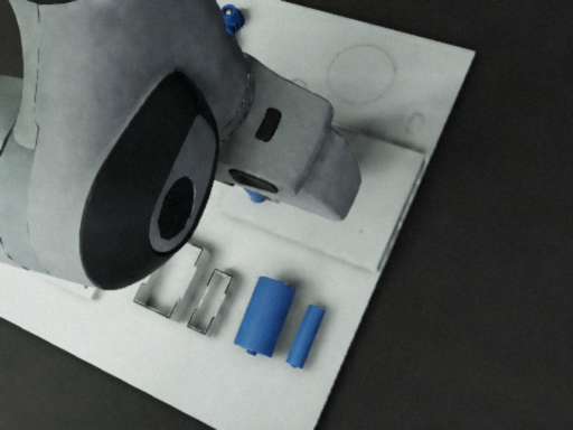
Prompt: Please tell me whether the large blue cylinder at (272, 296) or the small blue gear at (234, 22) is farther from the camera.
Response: small blue gear

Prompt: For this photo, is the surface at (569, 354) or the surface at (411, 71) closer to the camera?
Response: surface at (569, 354)

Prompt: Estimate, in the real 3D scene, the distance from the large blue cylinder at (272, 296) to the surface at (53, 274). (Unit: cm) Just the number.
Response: 23.4

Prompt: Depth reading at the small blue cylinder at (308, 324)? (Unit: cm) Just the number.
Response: 54.2

